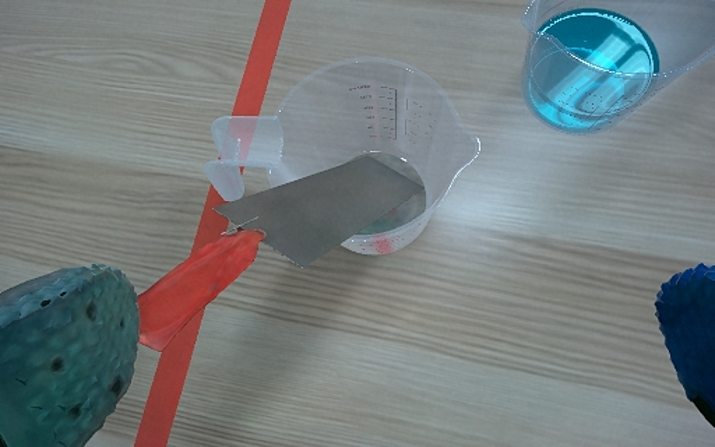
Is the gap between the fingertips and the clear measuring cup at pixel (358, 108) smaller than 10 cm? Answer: No.
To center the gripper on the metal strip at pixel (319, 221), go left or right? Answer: left
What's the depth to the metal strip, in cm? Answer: 20.9
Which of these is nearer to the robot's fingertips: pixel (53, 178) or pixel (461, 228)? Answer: pixel (461, 228)
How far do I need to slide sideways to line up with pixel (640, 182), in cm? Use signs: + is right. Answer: 16.7
